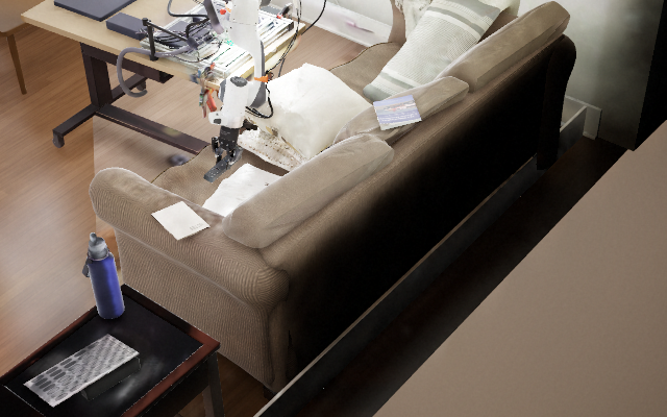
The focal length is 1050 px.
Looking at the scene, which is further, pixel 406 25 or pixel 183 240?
pixel 406 25

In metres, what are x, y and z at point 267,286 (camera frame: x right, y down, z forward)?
(-0.221, 0.259, 3.516)

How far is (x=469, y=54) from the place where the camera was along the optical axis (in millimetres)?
4251

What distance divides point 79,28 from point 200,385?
2064 millimetres

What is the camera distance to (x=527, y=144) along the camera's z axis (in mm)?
4738

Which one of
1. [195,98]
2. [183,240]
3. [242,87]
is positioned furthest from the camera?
[195,98]

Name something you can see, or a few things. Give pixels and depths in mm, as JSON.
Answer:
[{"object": "dark grey remote control", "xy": [211, 174], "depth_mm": 4022}, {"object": "grey patterned panel", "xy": [88, 369], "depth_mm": 3183}, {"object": "brown sofa cushion", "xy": [524, 35], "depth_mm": 4345}, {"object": "blue bottle", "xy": [101, 258], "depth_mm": 3249}, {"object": "white notepad", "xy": [184, 227], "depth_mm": 3634}]

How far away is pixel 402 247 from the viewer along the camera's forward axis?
4.18m

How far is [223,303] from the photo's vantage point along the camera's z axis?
3798 mm

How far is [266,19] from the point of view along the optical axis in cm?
468.9

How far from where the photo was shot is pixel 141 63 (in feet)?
14.89

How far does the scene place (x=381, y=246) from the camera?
158.99 inches

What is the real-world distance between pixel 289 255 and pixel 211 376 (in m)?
0.48

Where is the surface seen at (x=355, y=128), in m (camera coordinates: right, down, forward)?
(0.085, -0.302, 3.991)

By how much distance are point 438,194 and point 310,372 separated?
0.91 meters

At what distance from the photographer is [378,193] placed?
3.85 metres

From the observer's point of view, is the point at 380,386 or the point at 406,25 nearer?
the point at 380,386

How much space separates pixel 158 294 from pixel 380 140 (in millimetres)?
1070
